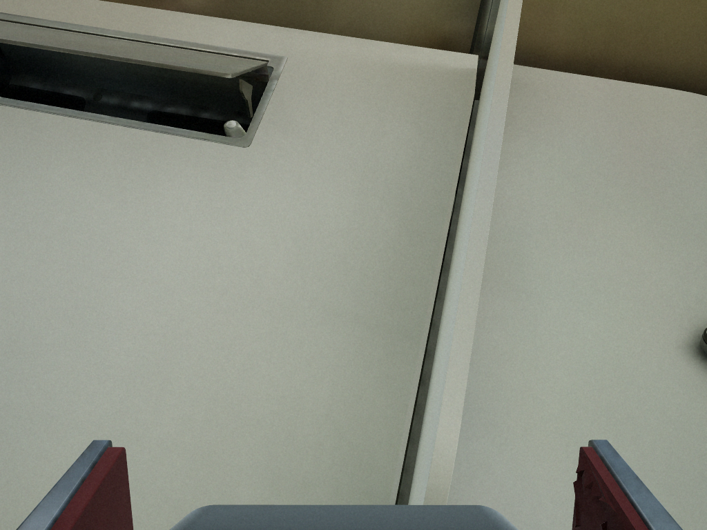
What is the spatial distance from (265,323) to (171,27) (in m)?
0.408

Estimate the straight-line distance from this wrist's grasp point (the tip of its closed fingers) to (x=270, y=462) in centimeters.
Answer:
35.7

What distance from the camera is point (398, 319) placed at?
0.531 metres

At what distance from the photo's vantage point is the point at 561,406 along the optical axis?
490 millimetres

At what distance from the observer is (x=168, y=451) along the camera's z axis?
469mm

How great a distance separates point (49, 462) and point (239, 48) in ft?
1.539

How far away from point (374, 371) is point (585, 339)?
17.1 cm

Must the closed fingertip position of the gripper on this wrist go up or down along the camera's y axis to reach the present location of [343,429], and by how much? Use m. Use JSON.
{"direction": "down", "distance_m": 0.076}

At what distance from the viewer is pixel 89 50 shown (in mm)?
649

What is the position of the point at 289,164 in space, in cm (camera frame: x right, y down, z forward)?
(-6.1, -9.6, 62.7)

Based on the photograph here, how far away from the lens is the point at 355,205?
599mm

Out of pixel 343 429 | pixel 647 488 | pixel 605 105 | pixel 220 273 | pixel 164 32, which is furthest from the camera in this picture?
pixel 164 32

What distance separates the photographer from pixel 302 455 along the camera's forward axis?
468 mm

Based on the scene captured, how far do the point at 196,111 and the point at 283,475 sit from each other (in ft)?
1.617

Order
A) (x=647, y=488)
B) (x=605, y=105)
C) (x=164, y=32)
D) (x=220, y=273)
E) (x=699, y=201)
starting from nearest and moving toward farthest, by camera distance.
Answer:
(x=647, y=488)
(x=220, y=273)
(x=699, y=201)
(x=605, y=105)
(x=164, y=32)

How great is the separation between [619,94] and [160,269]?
0.496 meters

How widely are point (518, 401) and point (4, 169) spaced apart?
510 mm

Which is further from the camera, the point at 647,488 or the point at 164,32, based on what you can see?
the point at 164,32

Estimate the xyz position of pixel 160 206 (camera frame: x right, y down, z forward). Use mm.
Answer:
(-176, -53, 597)

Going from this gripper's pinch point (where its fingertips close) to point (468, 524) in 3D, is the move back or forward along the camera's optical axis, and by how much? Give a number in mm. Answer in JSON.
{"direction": "back", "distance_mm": 87}

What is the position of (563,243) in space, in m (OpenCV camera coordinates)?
(0.184, -0.019, 0.576)

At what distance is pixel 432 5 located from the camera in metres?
0.710

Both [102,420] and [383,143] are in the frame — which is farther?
[383,143]

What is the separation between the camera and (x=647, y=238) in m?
0.580

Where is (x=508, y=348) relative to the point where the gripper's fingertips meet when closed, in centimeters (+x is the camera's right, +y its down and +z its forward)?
(12.3, 2.2, 39.1)

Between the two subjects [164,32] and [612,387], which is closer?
[612,387]

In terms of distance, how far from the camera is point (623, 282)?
0.553 meters
